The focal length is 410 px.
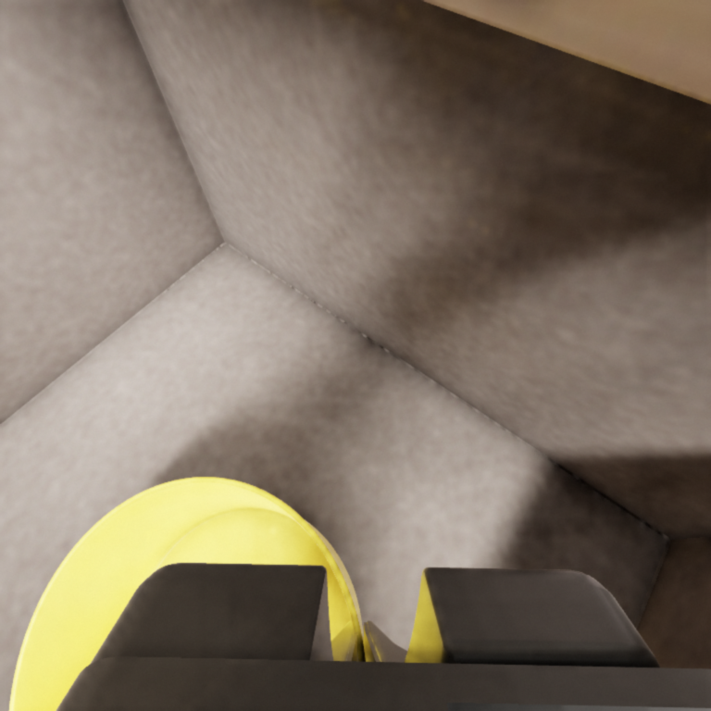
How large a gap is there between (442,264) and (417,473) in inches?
4.54

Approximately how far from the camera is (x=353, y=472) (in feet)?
0.729

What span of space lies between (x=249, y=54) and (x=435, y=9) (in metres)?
0.079

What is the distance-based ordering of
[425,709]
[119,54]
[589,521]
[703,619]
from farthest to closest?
1. [589,521]
2. [119,54]
3. [703,619]
4. [425,709]

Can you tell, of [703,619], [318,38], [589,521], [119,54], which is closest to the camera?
[318,38]

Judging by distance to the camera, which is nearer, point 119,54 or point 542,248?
point 542,248

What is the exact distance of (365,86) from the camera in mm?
126

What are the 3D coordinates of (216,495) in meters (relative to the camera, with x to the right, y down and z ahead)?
(-0.054, 0.054, 0.159)

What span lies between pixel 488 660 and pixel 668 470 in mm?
176

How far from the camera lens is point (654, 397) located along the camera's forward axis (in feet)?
0.471

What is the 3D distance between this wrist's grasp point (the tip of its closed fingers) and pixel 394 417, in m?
0.116

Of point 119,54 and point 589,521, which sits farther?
point 589,521

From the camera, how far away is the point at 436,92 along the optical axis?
113 mm

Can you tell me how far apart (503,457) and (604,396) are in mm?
79

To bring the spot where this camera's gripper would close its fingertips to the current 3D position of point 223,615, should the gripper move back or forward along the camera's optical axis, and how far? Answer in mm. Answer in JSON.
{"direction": "back", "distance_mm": 99}

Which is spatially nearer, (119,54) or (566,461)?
(119,54)

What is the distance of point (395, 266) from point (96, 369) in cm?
19.4

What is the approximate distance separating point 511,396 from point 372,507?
91 millimetres

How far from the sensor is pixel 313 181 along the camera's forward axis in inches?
7.02

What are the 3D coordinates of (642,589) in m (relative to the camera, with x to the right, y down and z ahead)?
(0.137, 0.111, 0.196)

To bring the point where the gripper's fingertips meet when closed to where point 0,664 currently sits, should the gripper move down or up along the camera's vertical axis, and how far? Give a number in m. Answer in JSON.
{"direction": "down", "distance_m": 0.044}

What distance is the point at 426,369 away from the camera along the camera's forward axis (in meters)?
0.242

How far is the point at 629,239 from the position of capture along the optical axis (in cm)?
10.9

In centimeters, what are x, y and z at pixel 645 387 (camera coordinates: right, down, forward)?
(10.1, 1.1, 14.3)

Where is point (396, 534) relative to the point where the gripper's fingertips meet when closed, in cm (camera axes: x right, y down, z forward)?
(1.9, -0.3, 7.0)

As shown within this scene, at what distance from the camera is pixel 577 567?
0.201 metres

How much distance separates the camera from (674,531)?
0.199 metres
